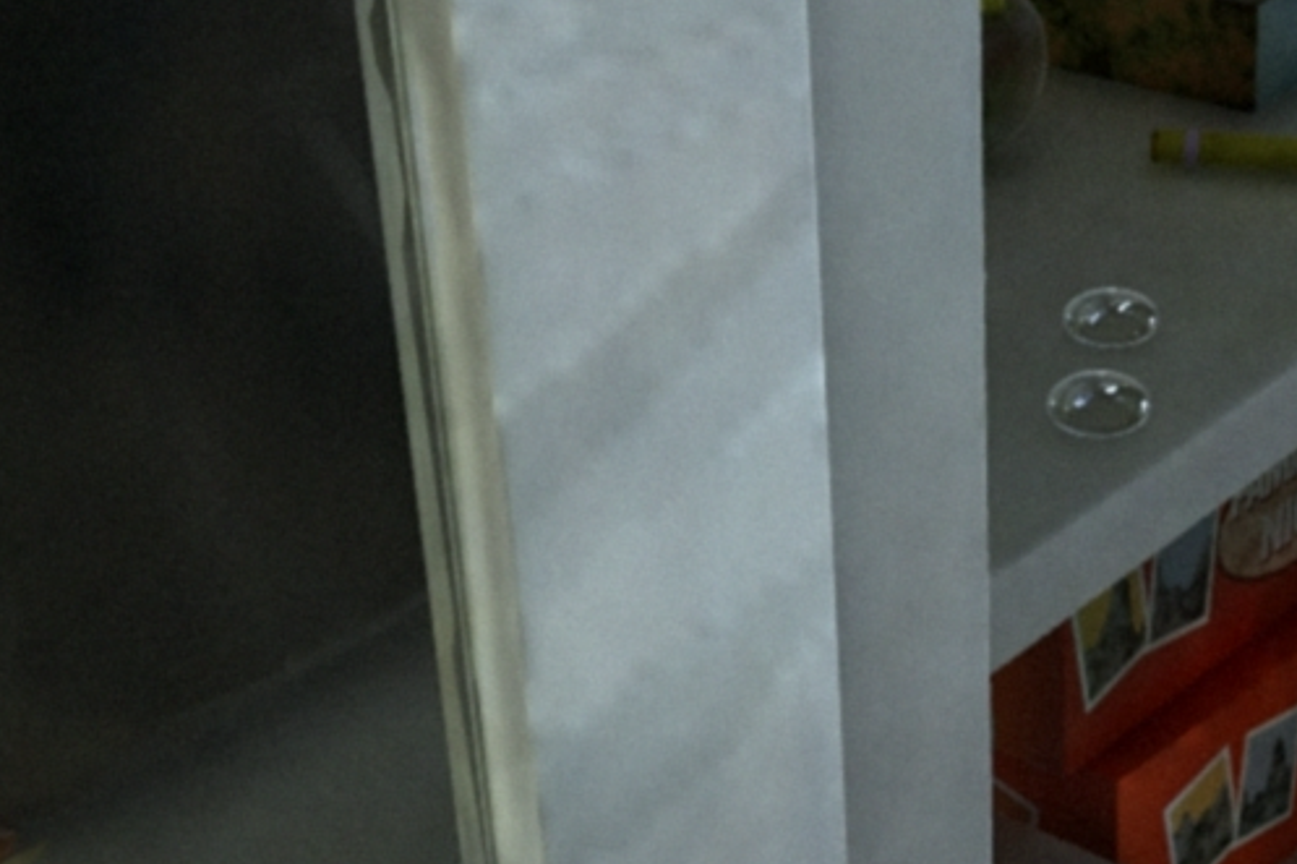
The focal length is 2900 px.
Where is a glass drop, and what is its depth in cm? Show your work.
Pixel: (1107, 392)
Opposite edges: (1046, 403), (1150, 403)
Apparent size = 1150 - 1046 = 104 px
True size ≈ 2.0 cm
Distance = focal length × true size / apparent size = 2900 × 2.0 / 104 = 55.8 cm
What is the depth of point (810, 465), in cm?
39.3
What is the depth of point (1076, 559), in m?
0.529
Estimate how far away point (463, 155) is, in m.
0.328
